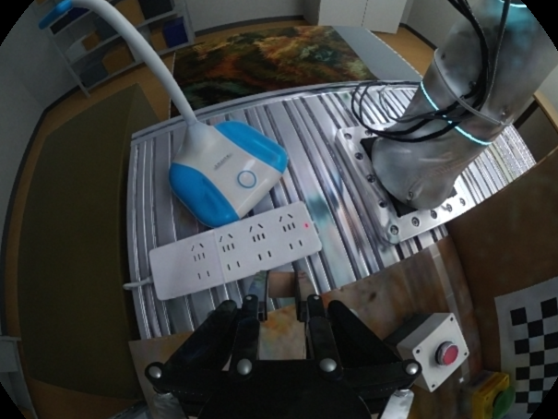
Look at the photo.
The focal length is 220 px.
distance the white power strip @ (251, 236) and the surface at (315, 353)
Use a full sentence.
The straight-line distance between the white power strip @ (251, 236) and the surface at (315, 353) is 21.8 cm.
What's the depth of the surface at (315, 353) in this frame? Answer in a sentence.
The distance between the camera and the surface at (315, 353) comes out to 7.6 cm.
For this image, determine the depth of the white power strip @ (251, 236). Tell me briefly.
The white power strip @ (251, 236) sits 28.7 cm from the camera.
For the surface at (236, 105) and the surface at (409, 149), whose distance to the camera is larger? Use a full sentence.
Comparing the surface at (409, 149) and the surface at (236, 105), the more distant object is the surface at (236, 105).
Distance from the surface at (221, 277) to the surface at (409, 149)? Use a full sentence.
A straight line from the surface at (409, 149) to the surface at (221, 277) would be 30.0 cm long.
depth from camera for the surface at (435, 342)
Tell me briefly.
The depth at the surface at (435, 342) is 17.8 cm.
